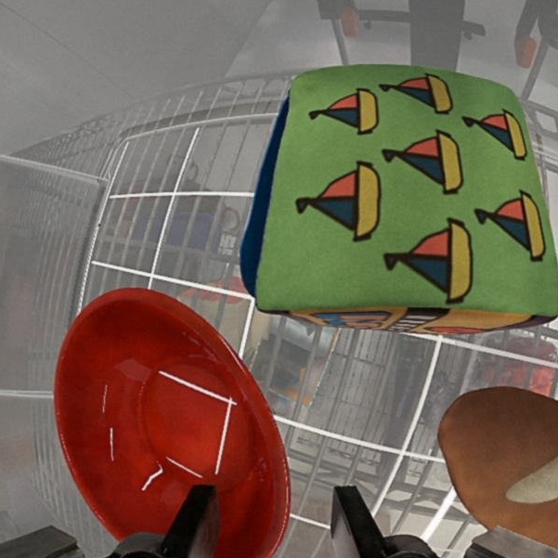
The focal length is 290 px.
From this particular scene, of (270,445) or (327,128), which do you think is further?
(270,445)

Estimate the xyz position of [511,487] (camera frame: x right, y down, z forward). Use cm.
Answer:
(8.4, 7.2, 6.0)

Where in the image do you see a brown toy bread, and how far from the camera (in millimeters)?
[508, 441], 70 millimeters

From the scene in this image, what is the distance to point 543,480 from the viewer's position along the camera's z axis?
2.08 inches

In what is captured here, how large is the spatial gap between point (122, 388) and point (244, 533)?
120 millimetres

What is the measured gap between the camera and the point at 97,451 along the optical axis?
0.143 m

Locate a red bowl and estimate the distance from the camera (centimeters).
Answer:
[116,330], 14.7 centimeters

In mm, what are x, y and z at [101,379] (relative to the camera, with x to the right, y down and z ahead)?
(-116, 63, 157)

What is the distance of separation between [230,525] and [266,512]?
1.51 inches

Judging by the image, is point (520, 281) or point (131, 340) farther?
point (131, 340)

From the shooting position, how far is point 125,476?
0.471 ft

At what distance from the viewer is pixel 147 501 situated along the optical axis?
13.5 centimetres

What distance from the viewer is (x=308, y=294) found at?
6.1cm

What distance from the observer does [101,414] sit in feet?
0.510

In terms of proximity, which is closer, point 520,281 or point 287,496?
point 520,281

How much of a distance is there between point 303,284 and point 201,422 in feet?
0.440

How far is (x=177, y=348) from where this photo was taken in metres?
0.158

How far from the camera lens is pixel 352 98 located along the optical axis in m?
0.065
